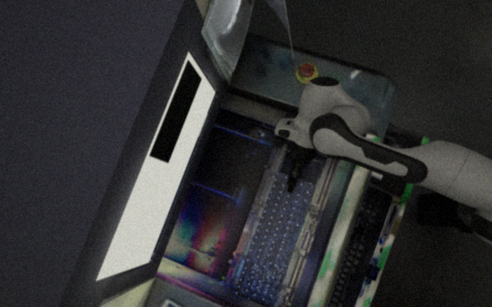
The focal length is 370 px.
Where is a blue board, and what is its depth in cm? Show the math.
Pixel: (263, 282)
Opposite edges: (256, 233), (294, 247)
Size in pixels = sqrt((294 - 256)^2 + (247 - 233)^2) = 40 px
True size: about 11.8 cm
Depth = focal length * true size / size in pixels = 370 * 11.8 / 40 = 109.2 cm
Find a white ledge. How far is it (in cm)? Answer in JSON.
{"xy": [378, 261], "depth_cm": 114.9}
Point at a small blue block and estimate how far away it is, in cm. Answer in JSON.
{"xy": [373, 273], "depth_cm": 111.6}
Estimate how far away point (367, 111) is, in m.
0.872
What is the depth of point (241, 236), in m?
1.075
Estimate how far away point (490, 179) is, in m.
0.711
